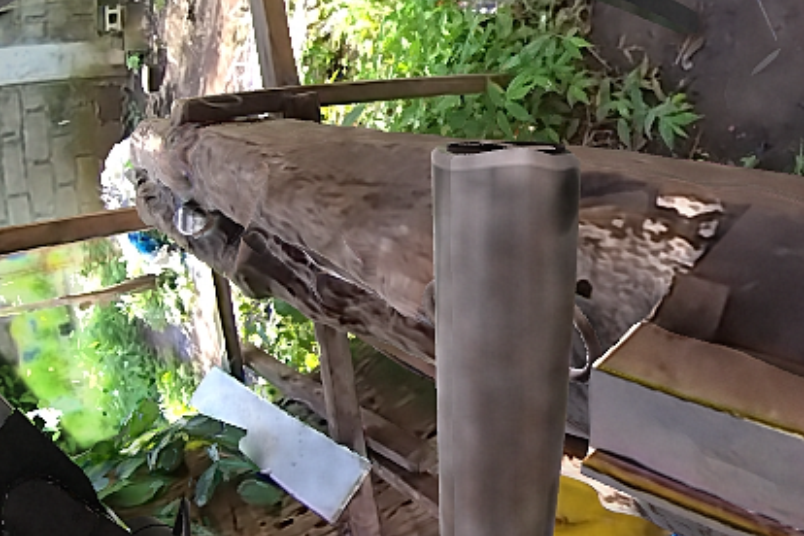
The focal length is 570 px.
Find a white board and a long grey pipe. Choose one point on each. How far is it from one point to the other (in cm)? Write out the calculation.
White board: pixel (303, 469), depth: about 89.5 cm
Long grey pipe: pixel (531, 206), depth: about 9.2 cm
Difference across the image: about 44.3 cm
Depth difference = 89.5 - 9.2 = 80.3 cm
Distance = sqrt(difference across the image^2 + depth difference^2) = sqrt(44.3^2 + 80.3^2) = 91.7 cm
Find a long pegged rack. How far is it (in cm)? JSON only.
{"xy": [661, 408], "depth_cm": 22.1}
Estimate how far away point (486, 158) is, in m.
0.091
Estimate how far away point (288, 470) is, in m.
0.911
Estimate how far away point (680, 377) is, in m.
0.224
